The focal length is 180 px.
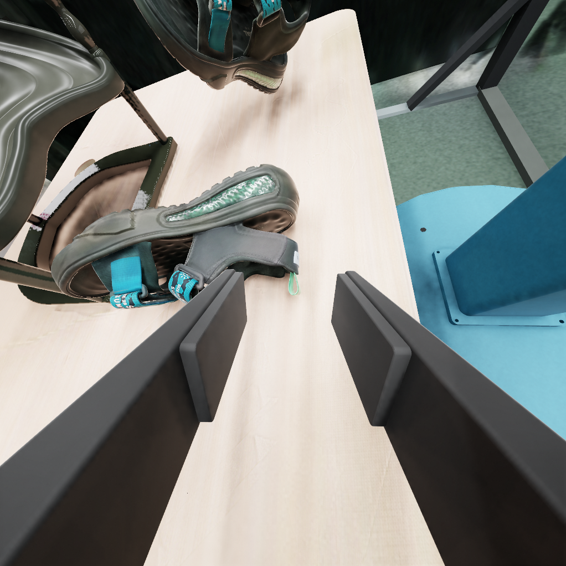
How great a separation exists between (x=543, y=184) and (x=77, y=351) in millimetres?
578

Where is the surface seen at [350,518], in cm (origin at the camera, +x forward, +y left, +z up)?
(10.5, -3.8, -13.3)

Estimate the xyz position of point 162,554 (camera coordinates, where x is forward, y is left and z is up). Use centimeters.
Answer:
(12.0, 7.9, -17.7)

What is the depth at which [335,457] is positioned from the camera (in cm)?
11.5

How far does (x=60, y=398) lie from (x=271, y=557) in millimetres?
232

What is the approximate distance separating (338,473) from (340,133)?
30.6 cm

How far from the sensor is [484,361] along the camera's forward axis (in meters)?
0.358

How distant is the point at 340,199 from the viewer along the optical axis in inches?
7.11

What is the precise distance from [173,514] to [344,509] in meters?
0.116

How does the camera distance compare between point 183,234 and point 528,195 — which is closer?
point 183,234

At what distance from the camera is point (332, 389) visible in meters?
0.128

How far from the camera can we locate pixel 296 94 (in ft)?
0.856

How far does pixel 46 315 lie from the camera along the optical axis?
231 millimetres

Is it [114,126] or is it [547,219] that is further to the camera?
[114,126]

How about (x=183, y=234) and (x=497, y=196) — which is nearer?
(x=183, y=234)

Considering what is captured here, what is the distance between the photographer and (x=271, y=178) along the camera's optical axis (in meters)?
0.128

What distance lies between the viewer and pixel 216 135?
275 mm
